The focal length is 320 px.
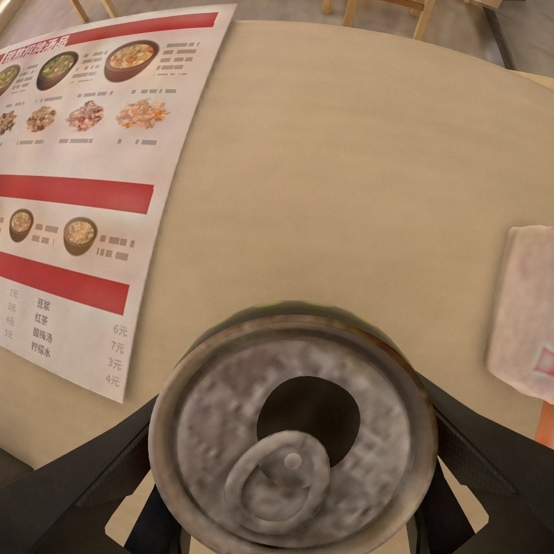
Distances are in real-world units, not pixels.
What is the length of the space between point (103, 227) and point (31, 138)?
0.408 ft

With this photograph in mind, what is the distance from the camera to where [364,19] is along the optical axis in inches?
40.41

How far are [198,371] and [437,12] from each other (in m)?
1.762

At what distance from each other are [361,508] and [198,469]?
34 millimetres

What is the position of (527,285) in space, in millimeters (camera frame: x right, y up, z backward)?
(134, -5, -137)

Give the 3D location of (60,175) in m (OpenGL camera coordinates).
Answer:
(-0.154, 0.072, -0.187)

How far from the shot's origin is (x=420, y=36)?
943 millimetres

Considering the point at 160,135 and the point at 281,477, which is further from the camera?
the point at 160,135

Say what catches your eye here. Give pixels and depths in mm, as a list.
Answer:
- menu sheet (78, 245): 180 mm
- can (249, 435): 56 mm

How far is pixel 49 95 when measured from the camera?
0.651ft

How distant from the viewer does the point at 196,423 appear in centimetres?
5.7

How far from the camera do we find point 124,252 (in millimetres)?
177

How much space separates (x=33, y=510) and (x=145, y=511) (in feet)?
0.155

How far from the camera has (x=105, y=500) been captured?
0.041m

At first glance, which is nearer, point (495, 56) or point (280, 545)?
point (280, 545)

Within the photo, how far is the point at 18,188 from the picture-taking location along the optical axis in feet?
0.621

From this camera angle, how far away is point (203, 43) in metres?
0.191

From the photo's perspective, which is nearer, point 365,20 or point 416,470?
point 416,470
